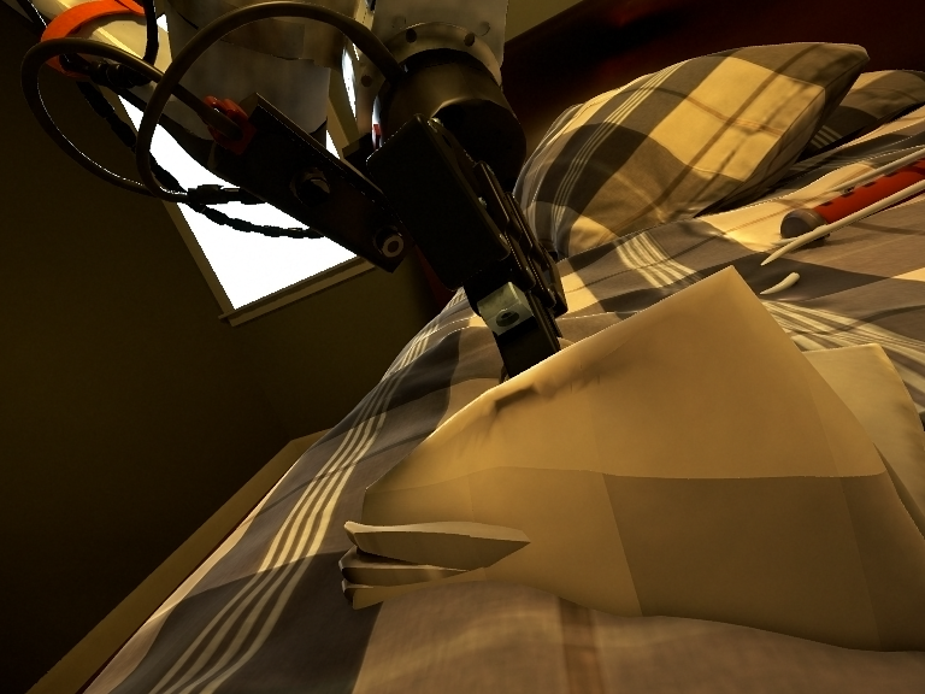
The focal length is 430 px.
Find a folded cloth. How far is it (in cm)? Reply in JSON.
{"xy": [743, 501], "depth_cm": 10.1}
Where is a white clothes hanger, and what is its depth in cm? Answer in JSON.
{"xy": [803, 237], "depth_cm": 39.2}
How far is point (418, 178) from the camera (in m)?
0.151
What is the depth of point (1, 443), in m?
1.232
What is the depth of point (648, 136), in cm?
63.0
